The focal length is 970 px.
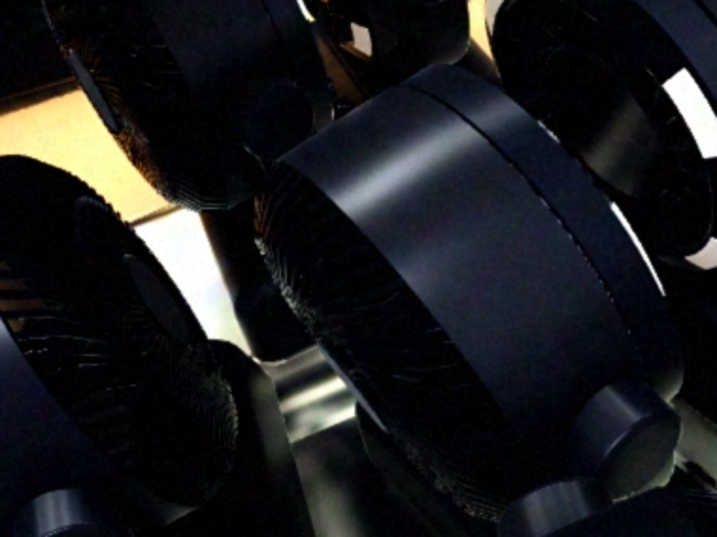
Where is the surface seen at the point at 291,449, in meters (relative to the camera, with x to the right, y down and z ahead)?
(-0.040, 0.110, 0.590)

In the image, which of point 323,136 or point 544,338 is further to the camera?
point 323,136

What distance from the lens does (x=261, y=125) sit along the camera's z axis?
515 mm

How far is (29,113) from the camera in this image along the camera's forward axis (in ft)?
3.11

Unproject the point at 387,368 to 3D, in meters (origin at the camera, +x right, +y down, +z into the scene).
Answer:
(0.010, 0.034, 0.324)

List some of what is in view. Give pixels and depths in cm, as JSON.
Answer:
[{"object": "fan", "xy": [176, 83], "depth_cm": 58.0}]

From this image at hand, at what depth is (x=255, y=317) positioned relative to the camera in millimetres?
615

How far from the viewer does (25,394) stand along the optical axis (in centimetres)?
37.0

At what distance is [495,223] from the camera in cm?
32.1

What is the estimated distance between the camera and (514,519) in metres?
0.32

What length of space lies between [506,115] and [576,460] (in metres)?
0.12

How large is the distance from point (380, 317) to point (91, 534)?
0.15m

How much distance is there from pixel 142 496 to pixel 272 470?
15.1 centimetres

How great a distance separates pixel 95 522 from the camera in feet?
1.24

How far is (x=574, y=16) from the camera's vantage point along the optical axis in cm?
41.3

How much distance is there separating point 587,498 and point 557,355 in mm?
49
